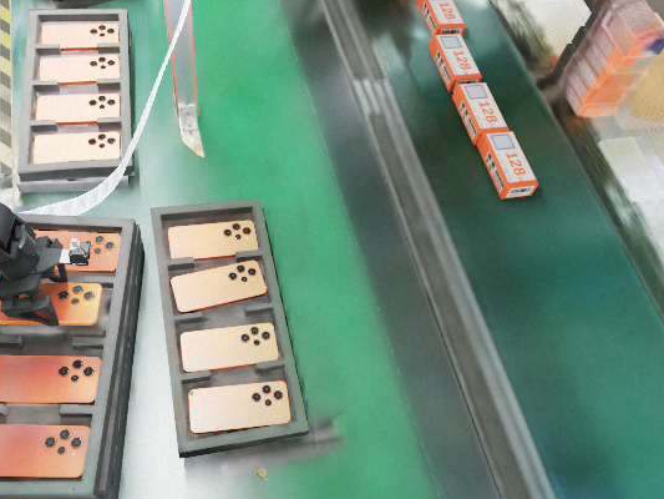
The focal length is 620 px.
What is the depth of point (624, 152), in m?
1.543
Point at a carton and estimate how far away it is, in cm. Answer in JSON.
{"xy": [486, 114], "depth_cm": 150.7}
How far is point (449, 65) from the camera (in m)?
1.573
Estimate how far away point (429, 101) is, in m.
1.562
